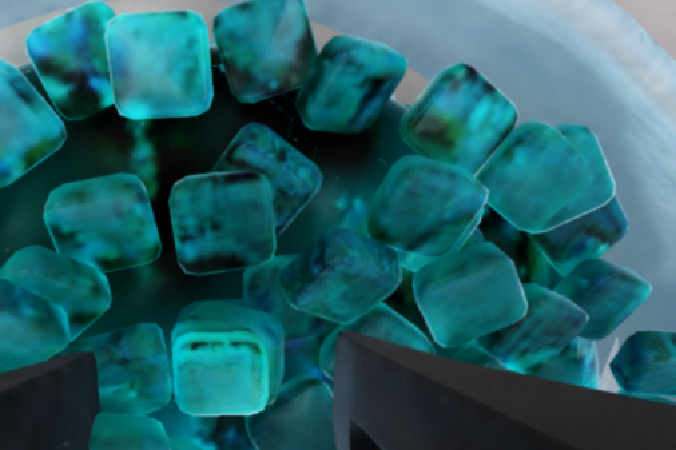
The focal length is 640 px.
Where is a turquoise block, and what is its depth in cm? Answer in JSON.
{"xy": [217, 369], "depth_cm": 10.2}
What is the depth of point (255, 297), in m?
0.108
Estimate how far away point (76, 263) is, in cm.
9.8
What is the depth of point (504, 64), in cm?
12.9
